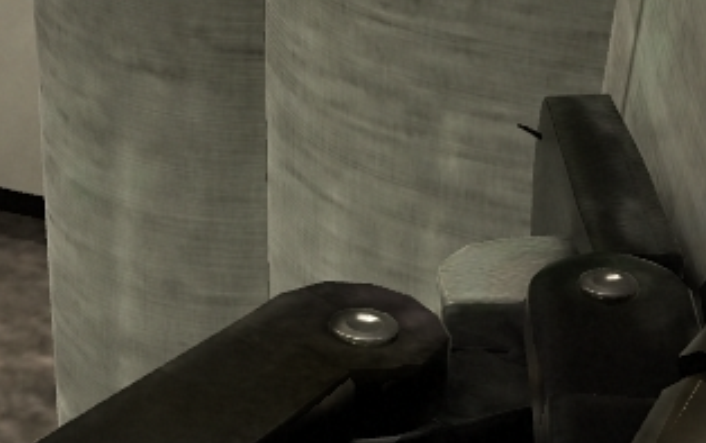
Which is farther out, point x=644, y=165 or point x=484, y=324? point x=644, y=165
Depth to point x=565, y=50, please. Roughly is fine. 24 cm
point x=549, y=79 vs point x=3, y=145, which is further away point x=3, y=145
